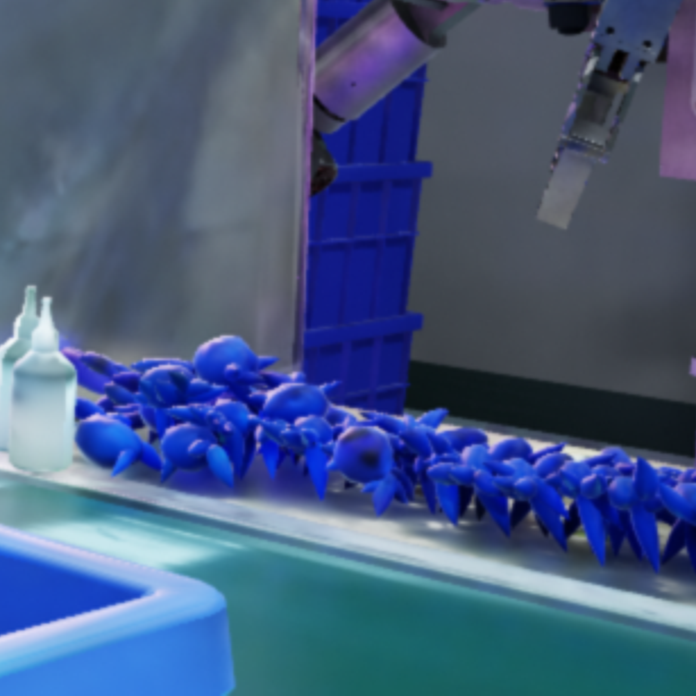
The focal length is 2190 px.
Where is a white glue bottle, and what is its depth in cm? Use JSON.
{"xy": [35, 379], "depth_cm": 124.5}
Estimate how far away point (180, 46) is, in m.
1.48
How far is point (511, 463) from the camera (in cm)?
115.0
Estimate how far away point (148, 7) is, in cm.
145.0
